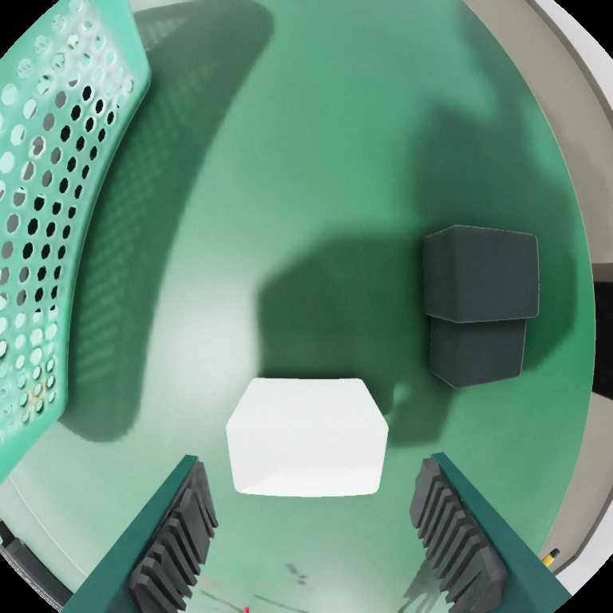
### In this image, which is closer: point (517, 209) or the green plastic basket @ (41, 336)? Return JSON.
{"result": "green plastic basket @ (41, 336)"}

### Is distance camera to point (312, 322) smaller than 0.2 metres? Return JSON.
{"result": true}

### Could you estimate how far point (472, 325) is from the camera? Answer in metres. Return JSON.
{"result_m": 0.089}

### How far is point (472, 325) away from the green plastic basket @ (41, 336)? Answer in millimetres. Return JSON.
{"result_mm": 193}

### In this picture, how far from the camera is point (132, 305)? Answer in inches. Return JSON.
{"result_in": 4.5}

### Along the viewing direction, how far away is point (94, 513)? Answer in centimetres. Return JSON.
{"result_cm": 12.9}

